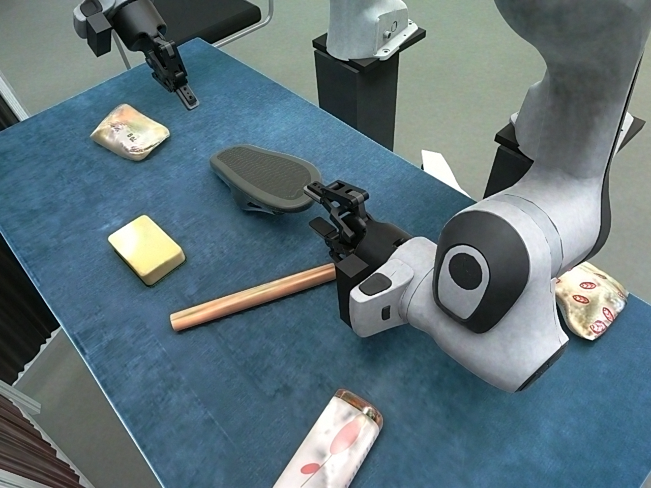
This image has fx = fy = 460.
The dark grey slipper at pixel (x=287, y=182) and the point at (x=559, y=3): which one is nearer to the camera? The point at (x=559, y=3) sits closer.
Pick the farther one: the yellow sponge at pixel (x=154, y=260) or the bottle at pixel (x=320, y=458). My answer is the yellow sponge.
Depth reading at the stick at pixel (x=231, y=300)? It's roughly 62.7 centimeters from the lens.
